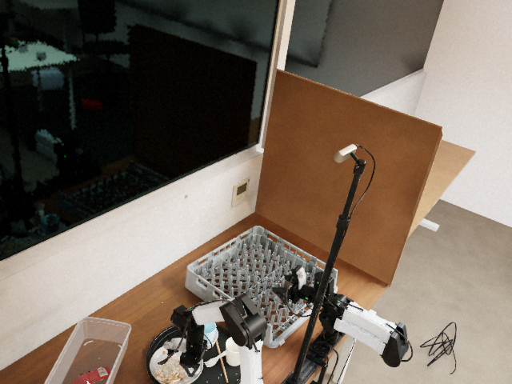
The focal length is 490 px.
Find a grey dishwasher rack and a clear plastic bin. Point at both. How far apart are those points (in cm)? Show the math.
Grey dishwasher rack: at (214, 262), depth ≈ 219.1 cm
Clear plastic bin: at (82, 346), depth ≈ 175.3 cm
Gap across the image ≈ 49.2 cm
Depth gap = 219.1 − 175.3 = 43.8 cm
Straight-line distance = √(gap across the image² + depth gap²) = √(49.2² + 43.8²) = 65.9 cm
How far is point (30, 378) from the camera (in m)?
1.617
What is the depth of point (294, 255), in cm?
229.0
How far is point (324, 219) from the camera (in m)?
2.389
